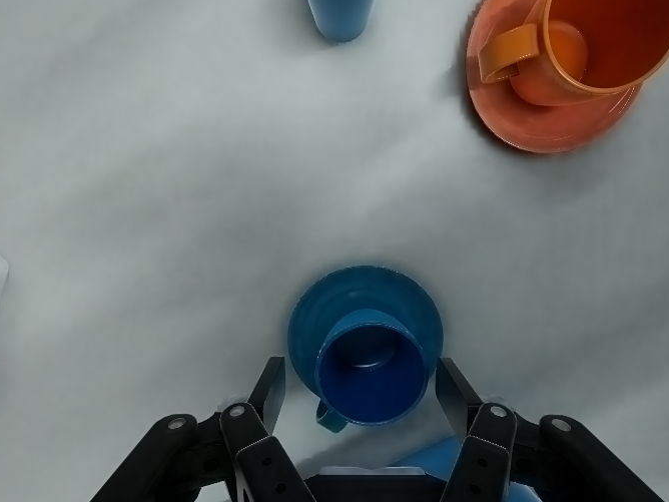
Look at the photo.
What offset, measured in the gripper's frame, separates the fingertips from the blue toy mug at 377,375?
1.3 cm right, 2.2 cm down, 2.2 cm forward

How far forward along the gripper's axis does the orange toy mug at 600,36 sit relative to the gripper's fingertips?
1.8 cm

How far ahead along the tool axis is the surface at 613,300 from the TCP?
3.3 cm

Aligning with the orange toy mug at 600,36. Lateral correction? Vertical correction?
12.3 cm right, 17.0 cm up

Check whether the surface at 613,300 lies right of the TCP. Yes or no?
Yes

